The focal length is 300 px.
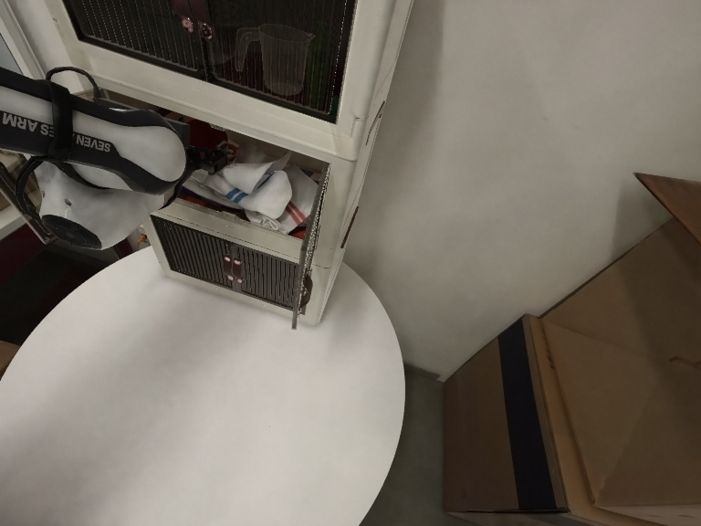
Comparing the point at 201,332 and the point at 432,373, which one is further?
the point at 432,373

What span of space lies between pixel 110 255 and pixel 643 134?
205.4cm

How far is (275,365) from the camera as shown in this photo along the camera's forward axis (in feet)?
2.496

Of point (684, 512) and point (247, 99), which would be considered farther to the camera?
point (684, 512)

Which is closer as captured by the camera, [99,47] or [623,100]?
[99,47]

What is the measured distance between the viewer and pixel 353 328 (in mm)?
874

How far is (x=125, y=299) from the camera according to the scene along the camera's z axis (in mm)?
793

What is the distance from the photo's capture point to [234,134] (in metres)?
0.810

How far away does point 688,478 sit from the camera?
0.539 meters

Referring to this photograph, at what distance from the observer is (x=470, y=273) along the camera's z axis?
3.301ft

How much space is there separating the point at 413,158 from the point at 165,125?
0.573 meters

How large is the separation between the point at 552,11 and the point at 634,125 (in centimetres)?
29.0

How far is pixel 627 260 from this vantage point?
76.7cm

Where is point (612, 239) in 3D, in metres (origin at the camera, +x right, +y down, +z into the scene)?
(0.699, -0.062, 0.795)

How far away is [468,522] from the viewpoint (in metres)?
1.244

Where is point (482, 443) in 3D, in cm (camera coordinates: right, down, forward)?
(48.0, 65.6, 108.6)

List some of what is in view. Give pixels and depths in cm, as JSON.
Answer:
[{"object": "big carton", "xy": [525, 438], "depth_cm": 86.4}, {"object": "folded white cloth", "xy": [200, 190], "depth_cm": 64.2}, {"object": "white towel", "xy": [239, 184], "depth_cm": 58.6}]

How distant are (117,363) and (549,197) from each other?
112.1cm
